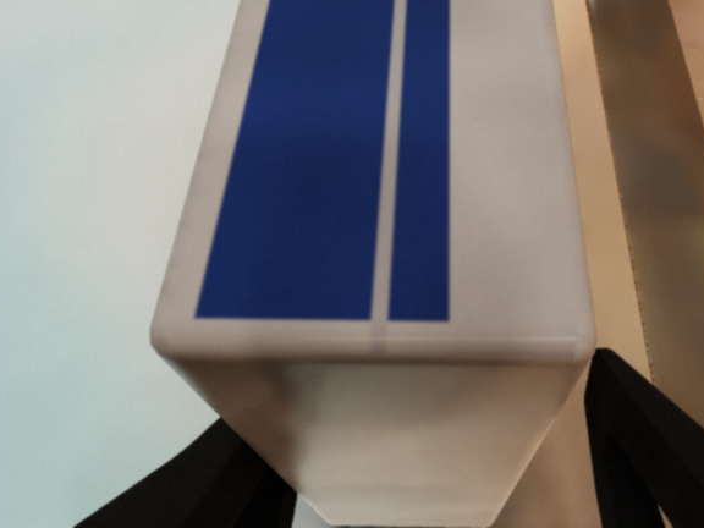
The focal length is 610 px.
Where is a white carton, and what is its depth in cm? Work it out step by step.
Position in the image: (444, 265)
Edge pixels: (167, 264), (587, 264)
Apparent span = 587 - 167 = 420 px
True span ≈ 3.8 cm
Distance = focal length * true span / apparent span = 610 * 3.8 / 420 = 5.5 cm
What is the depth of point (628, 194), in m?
0.19
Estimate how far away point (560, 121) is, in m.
0.06
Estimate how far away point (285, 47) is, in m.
0.07
